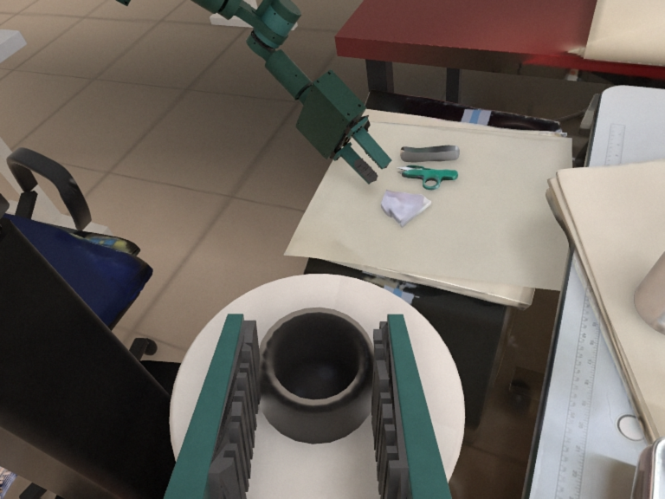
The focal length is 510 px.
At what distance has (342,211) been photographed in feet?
3.052

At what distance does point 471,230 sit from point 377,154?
204 mm

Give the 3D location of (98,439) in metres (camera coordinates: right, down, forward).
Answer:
(-0.254, 0.206, 0.550)

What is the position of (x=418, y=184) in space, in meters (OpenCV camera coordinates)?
(0.161, -0.120, 0.946)

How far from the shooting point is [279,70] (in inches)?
34.53

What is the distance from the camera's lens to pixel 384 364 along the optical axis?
0.385 ft

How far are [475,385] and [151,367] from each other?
64.2cm

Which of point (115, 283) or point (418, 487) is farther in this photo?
point (115, 283)

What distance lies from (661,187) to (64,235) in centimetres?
103.1

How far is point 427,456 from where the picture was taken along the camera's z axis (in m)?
0.096

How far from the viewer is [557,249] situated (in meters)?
0.808

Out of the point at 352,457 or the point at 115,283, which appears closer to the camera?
the point at 352,457

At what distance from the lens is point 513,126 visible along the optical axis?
3.399ft

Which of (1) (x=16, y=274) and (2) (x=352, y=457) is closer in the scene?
(2) (x=352, y=457)

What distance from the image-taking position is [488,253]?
32.33 inches

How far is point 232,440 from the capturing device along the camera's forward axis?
104 mm

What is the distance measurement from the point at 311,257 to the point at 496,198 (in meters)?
0.344
